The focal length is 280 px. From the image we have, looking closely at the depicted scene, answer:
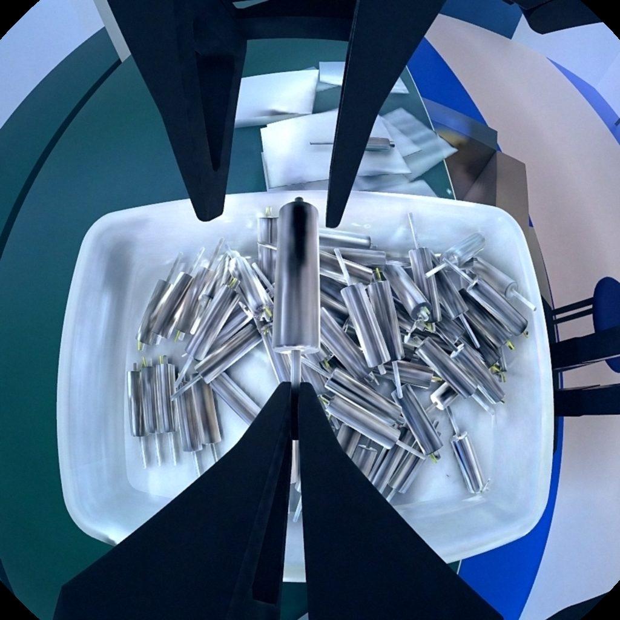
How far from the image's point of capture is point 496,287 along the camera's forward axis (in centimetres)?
17.9

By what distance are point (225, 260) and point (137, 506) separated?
20.7 centimetres

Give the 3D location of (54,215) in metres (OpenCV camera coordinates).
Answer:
(-0.340, -0.126, 0.253)

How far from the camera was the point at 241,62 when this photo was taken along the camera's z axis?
7.6 cm

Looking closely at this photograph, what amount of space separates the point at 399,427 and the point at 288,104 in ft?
1.119

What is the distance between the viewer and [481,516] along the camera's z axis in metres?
0.138

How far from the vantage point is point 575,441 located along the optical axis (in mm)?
812

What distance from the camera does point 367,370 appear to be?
0.169 metres

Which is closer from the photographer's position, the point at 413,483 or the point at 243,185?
the point at 413,483

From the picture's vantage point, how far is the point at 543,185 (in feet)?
3.916

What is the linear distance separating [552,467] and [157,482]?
146.3cm

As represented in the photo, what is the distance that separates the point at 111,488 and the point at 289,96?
17.13 inches

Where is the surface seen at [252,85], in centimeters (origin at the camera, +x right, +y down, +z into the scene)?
(-7.5, -29.3, 28.3)

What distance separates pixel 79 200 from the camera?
257mm

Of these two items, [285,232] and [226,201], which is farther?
[226,201]

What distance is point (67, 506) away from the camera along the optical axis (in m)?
0.113

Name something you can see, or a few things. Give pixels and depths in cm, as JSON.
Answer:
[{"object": "heaped steel cylinder", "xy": [383, 434], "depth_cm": 16.2}]

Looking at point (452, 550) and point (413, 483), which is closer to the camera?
point (452, 550)
